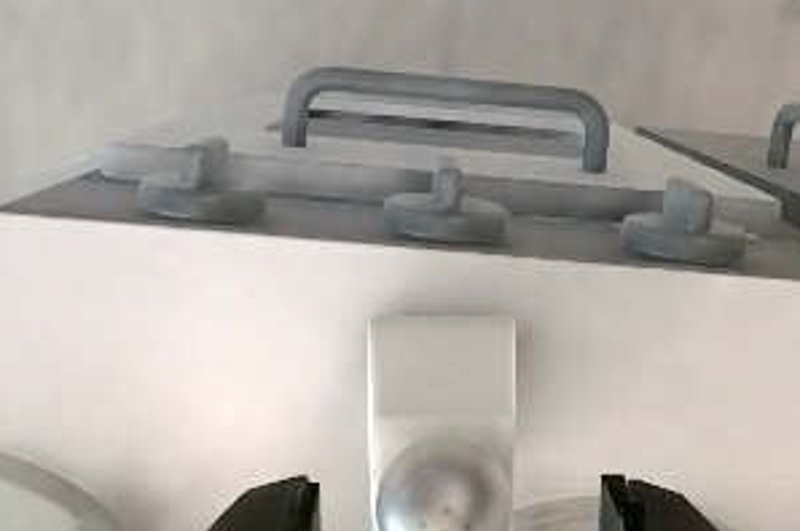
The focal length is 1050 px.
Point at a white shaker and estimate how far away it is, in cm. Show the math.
Location: (438, 441)
Edges: (367, 447), (515, 447)
Size in pixels = 515 - 367 = 148 px
Physical size ≈ 2.9 cm
Depth = focal length * physical size / size in pixels = 1050 * 2.9 / 148 = 20.6 cm
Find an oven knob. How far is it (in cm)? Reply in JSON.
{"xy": [455, 207], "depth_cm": 29.6}
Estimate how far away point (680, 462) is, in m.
0.266
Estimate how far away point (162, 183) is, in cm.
29.8
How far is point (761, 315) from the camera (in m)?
0.261
